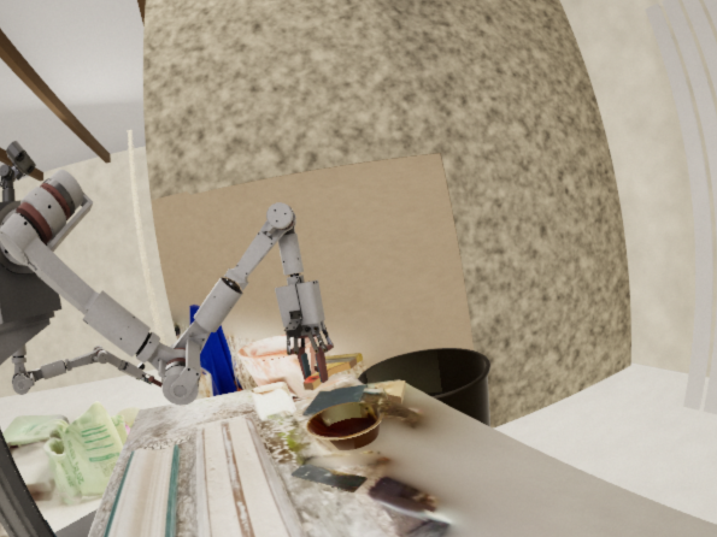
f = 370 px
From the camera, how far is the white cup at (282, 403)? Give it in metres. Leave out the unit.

0.93

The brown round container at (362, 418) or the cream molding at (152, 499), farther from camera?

brown round container

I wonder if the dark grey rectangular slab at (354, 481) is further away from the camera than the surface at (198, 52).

Nope

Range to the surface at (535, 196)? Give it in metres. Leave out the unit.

1.80

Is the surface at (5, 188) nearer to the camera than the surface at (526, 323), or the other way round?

surface at (5, 188)

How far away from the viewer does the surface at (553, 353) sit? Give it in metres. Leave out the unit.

1.86

